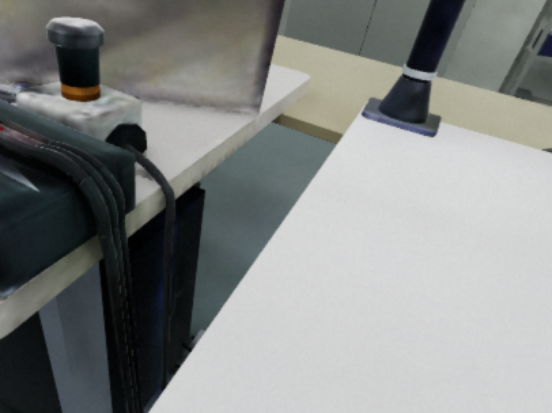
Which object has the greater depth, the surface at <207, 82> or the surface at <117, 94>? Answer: the surface at <207, 82>
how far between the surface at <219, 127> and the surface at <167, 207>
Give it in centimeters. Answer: 14.1 cm
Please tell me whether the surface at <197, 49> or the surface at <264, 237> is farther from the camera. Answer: the surface at <264, 237>
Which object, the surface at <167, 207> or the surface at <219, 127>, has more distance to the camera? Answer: the surface at <219, 127>
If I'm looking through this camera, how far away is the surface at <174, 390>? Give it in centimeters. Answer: 13.4 cm
